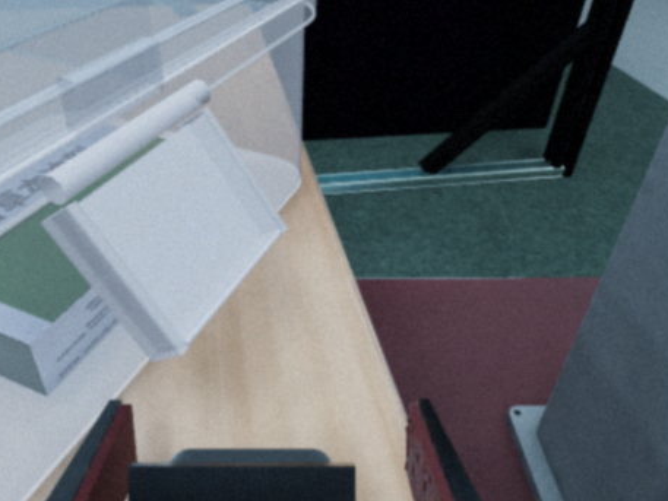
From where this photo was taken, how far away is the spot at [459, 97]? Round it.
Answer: ~1.7 meters
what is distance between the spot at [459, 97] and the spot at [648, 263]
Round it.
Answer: ~1.4 meters
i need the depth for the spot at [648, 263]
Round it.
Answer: ~0.4 meters
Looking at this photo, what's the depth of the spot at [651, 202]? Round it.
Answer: ~0.4 meters
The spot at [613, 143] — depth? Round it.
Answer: ~1.8 meters
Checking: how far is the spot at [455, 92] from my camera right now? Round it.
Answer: ~1.7 meters
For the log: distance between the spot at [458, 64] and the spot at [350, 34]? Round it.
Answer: ~0.3 meters
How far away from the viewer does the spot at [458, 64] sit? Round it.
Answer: ~1.6 meters
